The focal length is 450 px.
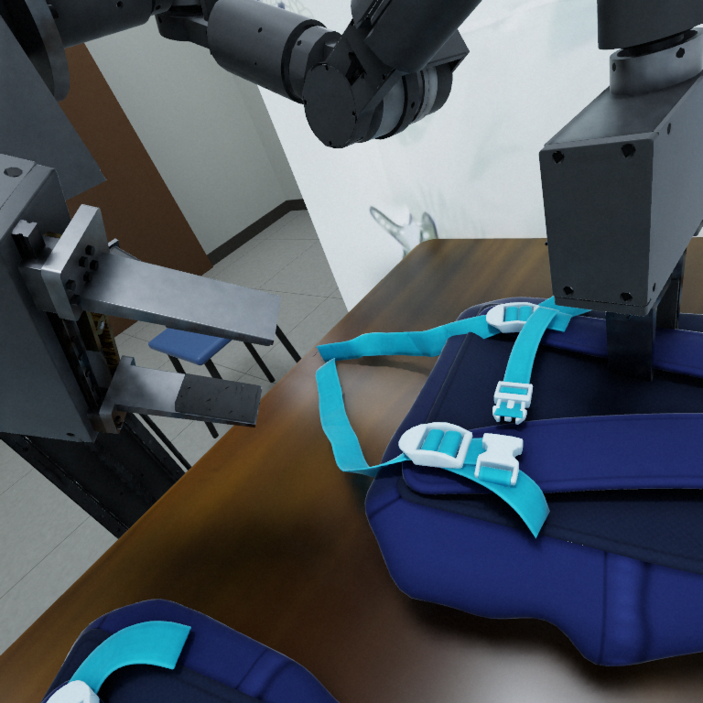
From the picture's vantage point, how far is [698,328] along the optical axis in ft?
1.054

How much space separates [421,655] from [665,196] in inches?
10.54

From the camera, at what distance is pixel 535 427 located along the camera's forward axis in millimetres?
264

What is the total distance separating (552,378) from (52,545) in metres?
1.818

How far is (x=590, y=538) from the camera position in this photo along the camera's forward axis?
0.219 meters

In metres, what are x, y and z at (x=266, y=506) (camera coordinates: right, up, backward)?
(-0.072, -0.133, -0.383)

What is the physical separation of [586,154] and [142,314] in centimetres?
19.1

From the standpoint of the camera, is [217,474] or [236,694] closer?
[236,694]

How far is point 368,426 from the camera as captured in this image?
417mm

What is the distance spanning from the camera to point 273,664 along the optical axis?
0.239 meters

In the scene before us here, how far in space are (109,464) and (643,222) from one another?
2.425 feet

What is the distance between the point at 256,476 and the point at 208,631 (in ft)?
0.527

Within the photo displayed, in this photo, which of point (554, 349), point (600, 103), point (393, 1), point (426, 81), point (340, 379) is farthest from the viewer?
point (340, 379)

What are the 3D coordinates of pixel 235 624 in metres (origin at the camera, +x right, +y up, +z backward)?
(-0.080, -0.189, -0.310)

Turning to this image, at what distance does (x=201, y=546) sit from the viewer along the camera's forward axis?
1.225 ft

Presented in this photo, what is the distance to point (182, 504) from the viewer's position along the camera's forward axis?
1.374 ft

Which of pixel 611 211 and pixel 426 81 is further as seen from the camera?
pixel 426 81

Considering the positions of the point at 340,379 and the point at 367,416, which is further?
the point at 340,379

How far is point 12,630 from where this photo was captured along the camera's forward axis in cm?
131.6

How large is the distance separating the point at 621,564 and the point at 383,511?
0.393ft

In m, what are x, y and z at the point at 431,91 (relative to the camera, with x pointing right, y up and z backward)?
(0.073, 0.237, -0.408)

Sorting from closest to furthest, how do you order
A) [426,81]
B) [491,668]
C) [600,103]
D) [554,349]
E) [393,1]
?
1. [600,103]
2. [491,668]
3. [393,1]
4. [554,349]
5. [426,81]

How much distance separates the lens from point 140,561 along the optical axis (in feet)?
1.255
